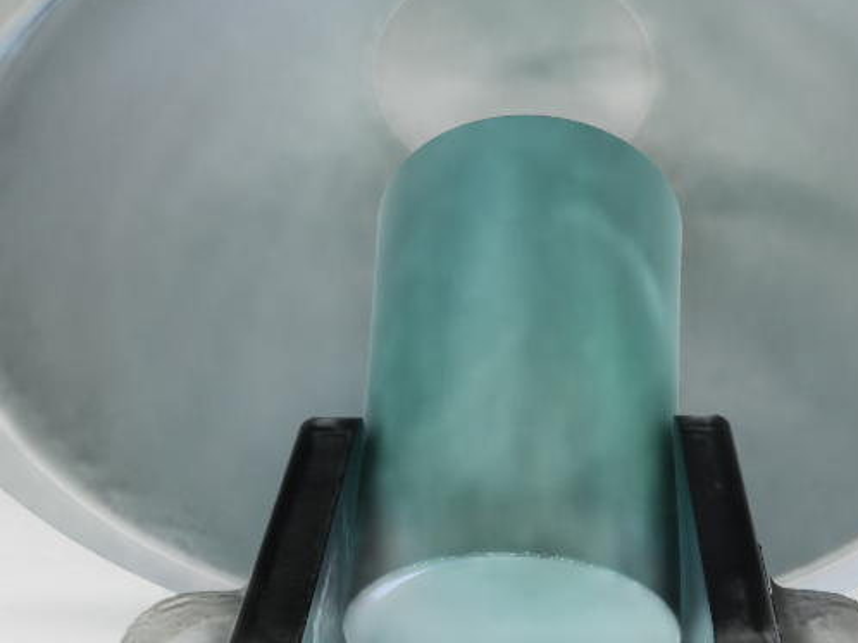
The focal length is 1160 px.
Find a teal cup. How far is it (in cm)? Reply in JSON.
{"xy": [521, 492], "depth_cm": 12.4}
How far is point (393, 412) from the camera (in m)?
0.138
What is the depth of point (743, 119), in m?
0.199
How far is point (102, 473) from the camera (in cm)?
18.1
